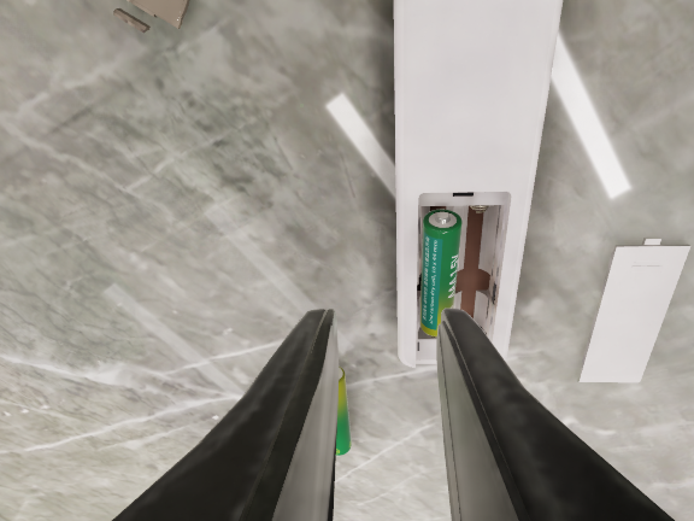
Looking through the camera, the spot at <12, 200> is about 14.8 cm away.
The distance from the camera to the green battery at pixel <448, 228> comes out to 10.7 cm.
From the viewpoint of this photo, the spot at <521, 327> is 15.3 cm away.
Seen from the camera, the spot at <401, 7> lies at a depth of 8.8 cm.
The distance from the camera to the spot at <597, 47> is 10.7 cm.
